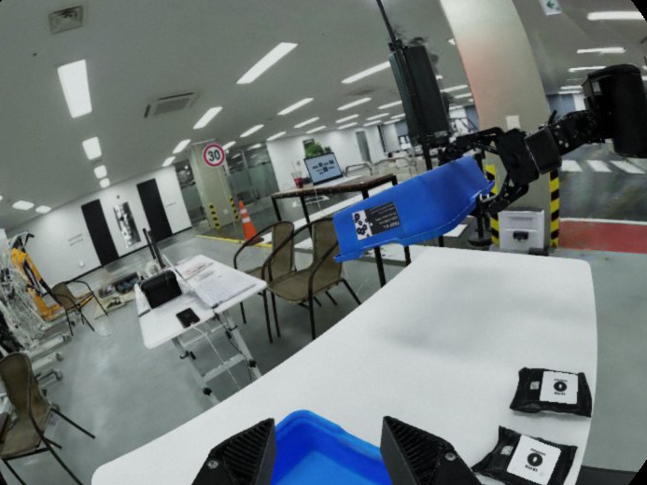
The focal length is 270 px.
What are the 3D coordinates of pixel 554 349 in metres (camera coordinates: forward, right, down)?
(0.351, 0.428, 0.197)

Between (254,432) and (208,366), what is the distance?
6.558 feet

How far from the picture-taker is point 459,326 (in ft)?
1.696

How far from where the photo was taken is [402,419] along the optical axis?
353mm

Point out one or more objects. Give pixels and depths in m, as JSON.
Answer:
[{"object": "blue bin", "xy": [394, 211], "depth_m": 0.362}, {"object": "laptop", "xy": [323, 173], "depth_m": 1.995}, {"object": "black packet", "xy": [510, 454], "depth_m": 0.206}, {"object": "table", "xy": [308, 190], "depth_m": 2.009}, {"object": "chair", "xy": [293, 287], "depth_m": 1.726}]

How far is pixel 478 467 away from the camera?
218mm

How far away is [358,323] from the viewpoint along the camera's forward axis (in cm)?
64.1

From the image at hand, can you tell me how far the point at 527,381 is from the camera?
30.0 centimetres

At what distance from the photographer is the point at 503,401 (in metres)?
0.311

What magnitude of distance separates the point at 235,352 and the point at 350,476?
5.934ft

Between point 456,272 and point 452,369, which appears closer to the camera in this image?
point 452,369

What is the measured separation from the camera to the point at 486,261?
0.732m

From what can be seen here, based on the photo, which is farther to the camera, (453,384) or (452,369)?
(452,369)

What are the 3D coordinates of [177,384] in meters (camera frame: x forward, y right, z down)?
(1.569, -1.030, 1.019)

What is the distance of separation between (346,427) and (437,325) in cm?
30.2

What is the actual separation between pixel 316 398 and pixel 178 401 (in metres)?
1.539

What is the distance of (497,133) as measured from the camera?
32.6 cm

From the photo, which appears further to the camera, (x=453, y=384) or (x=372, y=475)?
(x=453, y=384)
